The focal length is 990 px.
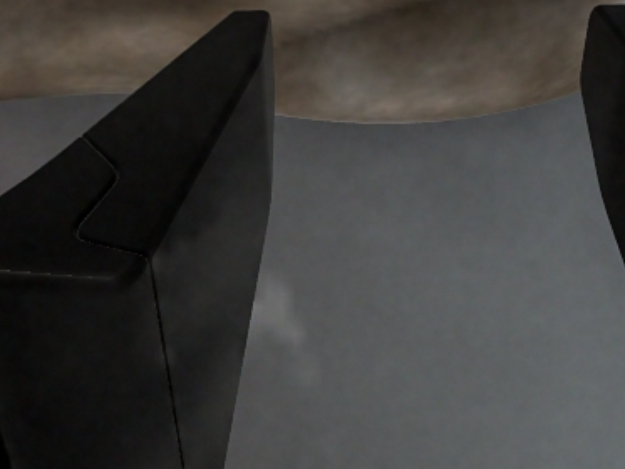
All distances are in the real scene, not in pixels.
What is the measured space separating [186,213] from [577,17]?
0.122m

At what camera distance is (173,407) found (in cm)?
7.1

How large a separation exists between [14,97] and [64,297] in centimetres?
16.0

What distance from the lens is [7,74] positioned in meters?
0.183

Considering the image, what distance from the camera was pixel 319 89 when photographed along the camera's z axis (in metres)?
0.182

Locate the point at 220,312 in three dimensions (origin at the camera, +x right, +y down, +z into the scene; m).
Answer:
(-0.008, 0.006, 0.083)

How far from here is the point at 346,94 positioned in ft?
0.590

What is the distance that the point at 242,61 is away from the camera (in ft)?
0.296

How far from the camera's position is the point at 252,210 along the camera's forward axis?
0.094 metres

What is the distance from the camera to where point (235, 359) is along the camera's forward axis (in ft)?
0.300

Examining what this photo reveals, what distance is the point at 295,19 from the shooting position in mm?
180

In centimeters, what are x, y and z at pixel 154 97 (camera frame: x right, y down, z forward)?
(-1.3, -1.2, 8.3)

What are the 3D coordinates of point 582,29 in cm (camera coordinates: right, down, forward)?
(4.8, -3.6, 17.3)

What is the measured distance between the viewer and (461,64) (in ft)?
0.562
